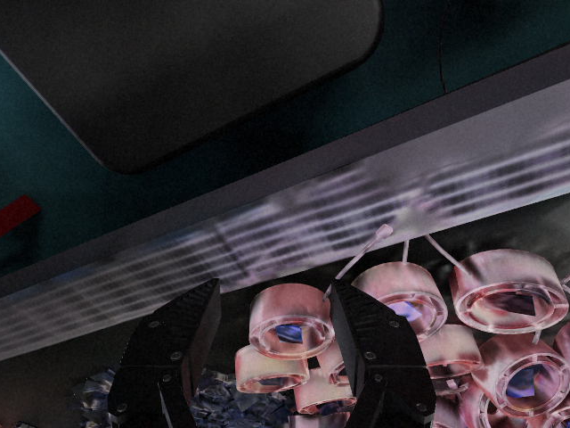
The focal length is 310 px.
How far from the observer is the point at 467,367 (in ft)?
0.747

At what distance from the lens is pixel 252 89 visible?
1.736 feet

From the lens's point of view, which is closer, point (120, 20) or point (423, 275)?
point (423, 275)

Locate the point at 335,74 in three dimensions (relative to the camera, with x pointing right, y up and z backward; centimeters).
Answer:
(8.3, 23.0, -51.9)

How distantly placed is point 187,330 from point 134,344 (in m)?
0.022

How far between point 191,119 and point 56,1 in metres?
0.243

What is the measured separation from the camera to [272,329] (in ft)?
0.728

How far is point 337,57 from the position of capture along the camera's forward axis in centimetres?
50.3

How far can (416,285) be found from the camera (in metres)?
0.181

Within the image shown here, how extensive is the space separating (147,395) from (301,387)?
0.174 meters

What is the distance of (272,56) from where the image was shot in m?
0.500

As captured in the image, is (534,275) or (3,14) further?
(3,14)

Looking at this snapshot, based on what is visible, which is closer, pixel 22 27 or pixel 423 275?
pixel 423 275

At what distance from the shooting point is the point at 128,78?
516 millimetres

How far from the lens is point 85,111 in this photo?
545 mm

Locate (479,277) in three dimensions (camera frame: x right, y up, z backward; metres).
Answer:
(0.112, -0.037, -0.183)

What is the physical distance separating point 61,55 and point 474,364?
2.173 feet
